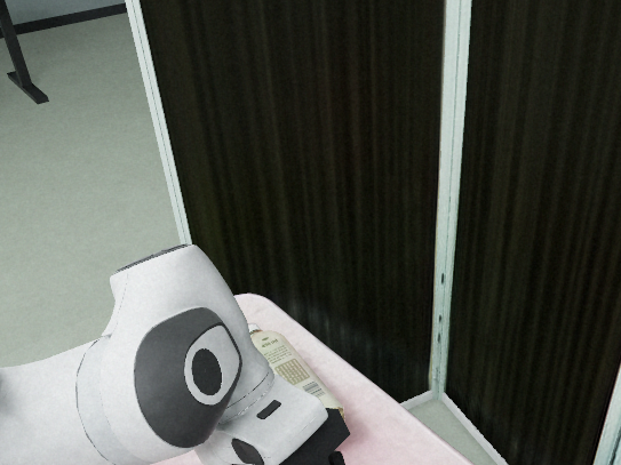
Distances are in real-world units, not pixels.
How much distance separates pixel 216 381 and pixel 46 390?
4.38 inches

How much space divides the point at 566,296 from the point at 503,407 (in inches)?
17.27

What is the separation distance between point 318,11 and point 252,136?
24.6 centimetres

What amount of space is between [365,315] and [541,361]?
420mm

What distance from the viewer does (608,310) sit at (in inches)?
41.27

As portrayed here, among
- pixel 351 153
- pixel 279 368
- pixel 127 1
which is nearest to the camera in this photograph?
pixel 279 368

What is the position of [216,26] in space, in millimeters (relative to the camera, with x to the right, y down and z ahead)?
(-150, -332, 1040)

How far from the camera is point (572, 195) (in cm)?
105.7

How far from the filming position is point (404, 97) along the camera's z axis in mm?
1256

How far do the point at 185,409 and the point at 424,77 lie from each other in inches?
38.83

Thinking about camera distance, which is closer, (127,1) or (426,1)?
(127,1)

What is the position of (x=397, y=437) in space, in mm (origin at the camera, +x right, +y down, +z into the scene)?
(110, 259, 800)

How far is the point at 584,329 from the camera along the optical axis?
1120 millimetres

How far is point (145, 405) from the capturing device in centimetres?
40.6

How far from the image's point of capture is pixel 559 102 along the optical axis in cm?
102.8

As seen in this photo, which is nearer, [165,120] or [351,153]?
[165,120]

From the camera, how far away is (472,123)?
4.198 ft

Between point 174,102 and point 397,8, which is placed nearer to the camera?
point 174,102

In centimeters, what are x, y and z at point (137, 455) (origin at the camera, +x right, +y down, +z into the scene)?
(-11.2, 14.5, 42.2)

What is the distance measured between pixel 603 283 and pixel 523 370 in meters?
0.37

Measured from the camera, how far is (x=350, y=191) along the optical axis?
1.31 m

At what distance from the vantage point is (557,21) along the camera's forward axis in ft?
3.23

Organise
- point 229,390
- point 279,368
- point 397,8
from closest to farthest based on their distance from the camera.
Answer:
point 229,390
point 279,368
point 397,8
